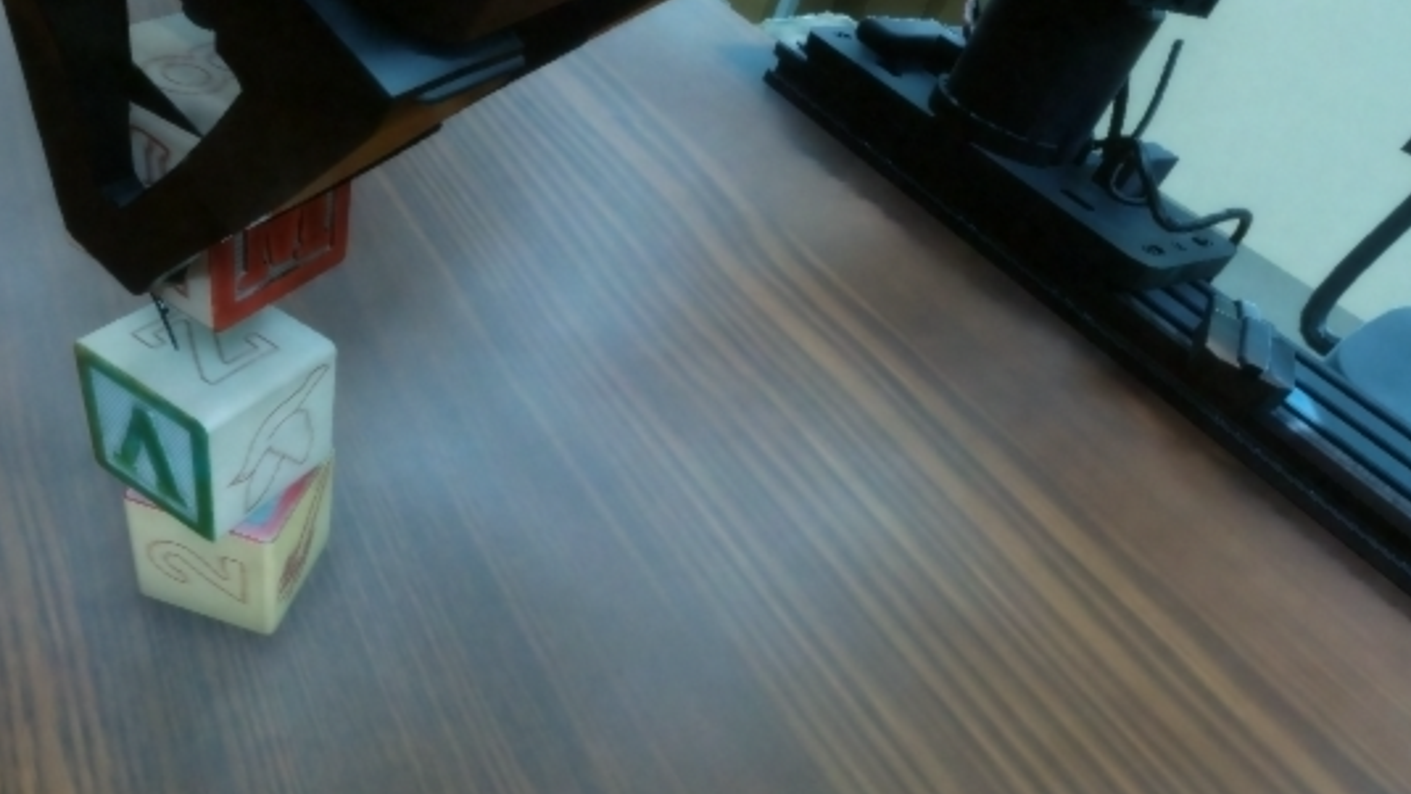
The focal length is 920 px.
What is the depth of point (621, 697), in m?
0.198
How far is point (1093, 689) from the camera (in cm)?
23.2
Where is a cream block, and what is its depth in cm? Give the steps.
Position in the image: (180, 565)
Opposite edges: (137, 575), (329, 532)
Apparent size = sqrt((329 - 137)**2 + (575 - 532)**2) = 197 px
Actual size ~ 3.9 cm
Distance from the camera = focal length * actual size / apparent size = 920 * 3.9 / 197 = 18.2 cm
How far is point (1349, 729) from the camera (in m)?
0.243
